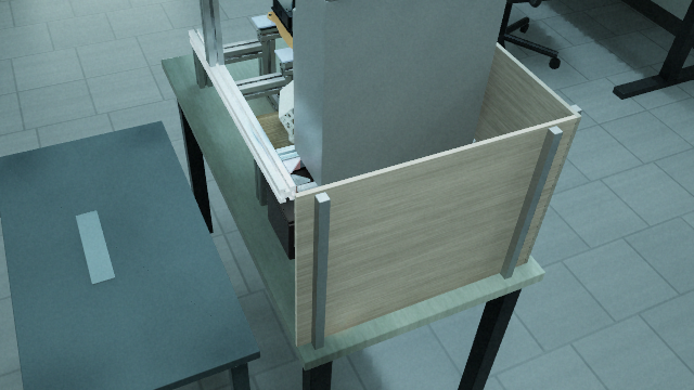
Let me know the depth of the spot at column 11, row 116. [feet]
9.6 ft
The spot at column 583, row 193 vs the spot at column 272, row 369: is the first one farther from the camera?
Yep
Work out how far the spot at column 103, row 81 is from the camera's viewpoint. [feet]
10.3 ft
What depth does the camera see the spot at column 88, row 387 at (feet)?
4.0 ft
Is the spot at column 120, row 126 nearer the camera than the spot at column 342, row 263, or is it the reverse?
The spot at column 342, row 263
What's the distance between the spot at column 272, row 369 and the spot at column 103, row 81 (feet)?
5.9 ft
